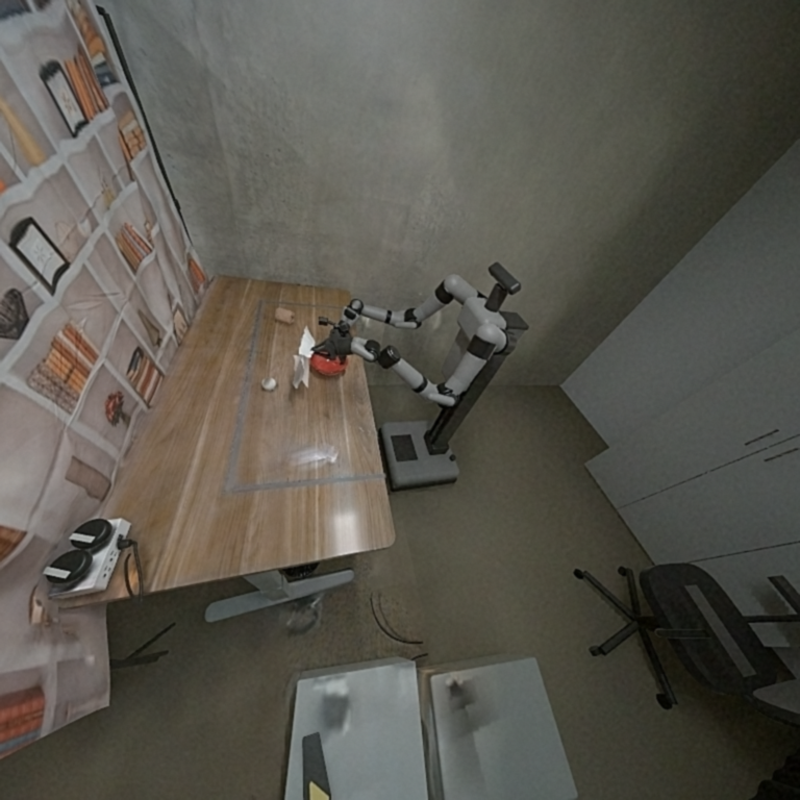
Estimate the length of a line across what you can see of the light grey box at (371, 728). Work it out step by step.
Actual span ≈ 44.7 cm
Edges: (292, 728), (421, 728)
Span in pixels = 421 - 292 = 129 px
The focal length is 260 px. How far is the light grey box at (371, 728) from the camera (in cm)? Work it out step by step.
Distance = focal length * actual span / span in pixels = 260 * 44.7 / 129 = 90.1 cm
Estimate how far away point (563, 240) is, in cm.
172.5
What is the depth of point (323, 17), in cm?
91.1
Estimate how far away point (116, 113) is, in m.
0.805
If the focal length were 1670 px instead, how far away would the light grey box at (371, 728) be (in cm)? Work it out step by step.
Distance = focal length * actual span / span in pixels = 1670 * 44.7 / 129 = 578.7 cm
